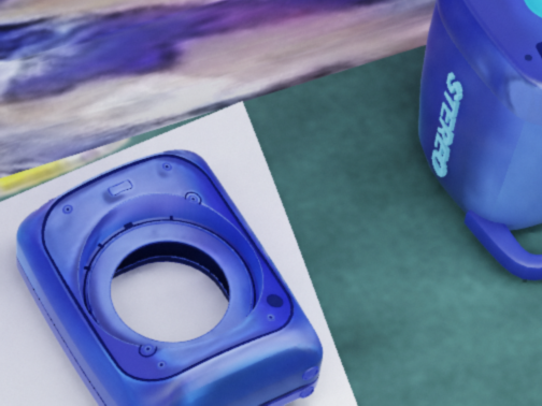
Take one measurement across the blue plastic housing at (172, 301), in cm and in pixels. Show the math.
Physical size ≈ 17.8 cm
Edges: (71, 363), (263, 247)
Size in the image = √((263 - 71)² + (363 - 247)²) = 224 px
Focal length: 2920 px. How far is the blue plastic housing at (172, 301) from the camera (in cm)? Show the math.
Depth = focal length · physical size / size in the image = 2920 · 17.8 / 224 = 232.0 cm
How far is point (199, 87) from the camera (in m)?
2.523
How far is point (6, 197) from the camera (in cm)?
242.9
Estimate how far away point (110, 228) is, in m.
2.340
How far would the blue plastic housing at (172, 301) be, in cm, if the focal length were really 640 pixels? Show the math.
Depth = focal length · physical size / size in the image = 640 · 17.8 / 224 = 50.9 cm
